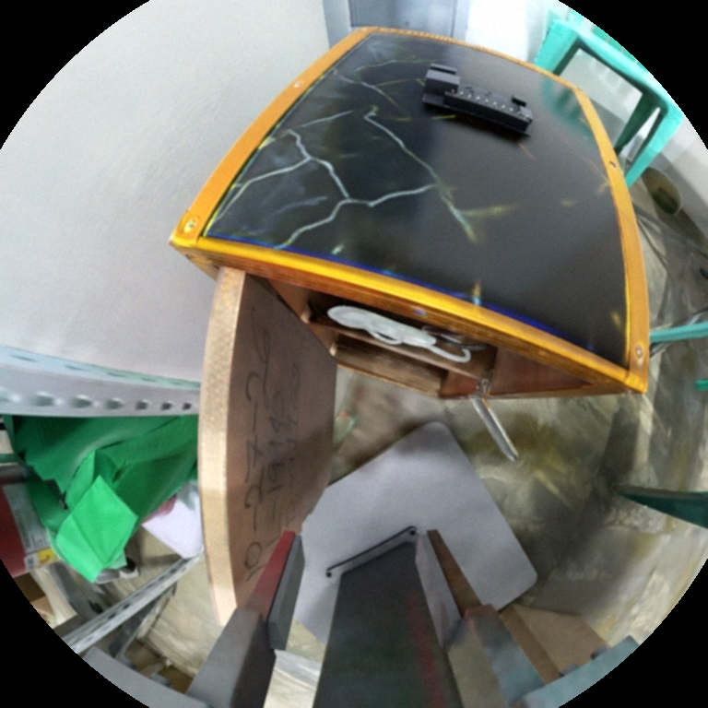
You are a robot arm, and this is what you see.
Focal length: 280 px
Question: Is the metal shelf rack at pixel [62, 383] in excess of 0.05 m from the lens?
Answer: yes

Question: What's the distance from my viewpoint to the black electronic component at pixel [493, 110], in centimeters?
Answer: 10 cm, roughly.

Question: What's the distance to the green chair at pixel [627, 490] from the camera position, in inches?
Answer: Approximately 14 in.

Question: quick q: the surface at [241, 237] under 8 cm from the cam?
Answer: no

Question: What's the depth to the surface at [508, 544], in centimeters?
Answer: The depth is 41 cm.

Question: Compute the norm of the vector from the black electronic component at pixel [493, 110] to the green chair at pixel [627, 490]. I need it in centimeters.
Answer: Around 74 cm, point to point.

